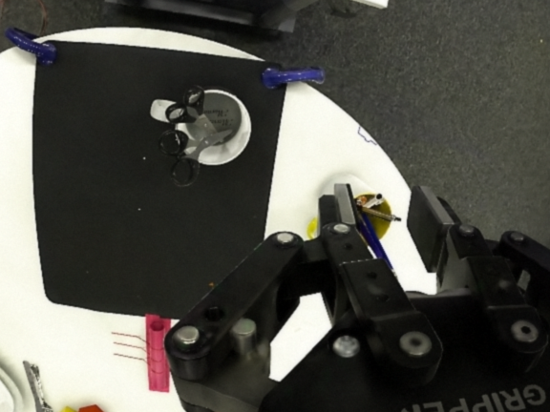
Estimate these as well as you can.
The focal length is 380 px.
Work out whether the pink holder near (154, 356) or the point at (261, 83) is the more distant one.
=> The pink holder near (154, 356).
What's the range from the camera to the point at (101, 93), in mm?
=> 484 millimeters.
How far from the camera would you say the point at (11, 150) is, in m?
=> 0.49 meters.
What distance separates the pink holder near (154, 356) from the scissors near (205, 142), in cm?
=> 40 centimeters.
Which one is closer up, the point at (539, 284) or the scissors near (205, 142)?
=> The point at (539, 284).
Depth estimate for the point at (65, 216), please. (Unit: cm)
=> 54 centimeters.
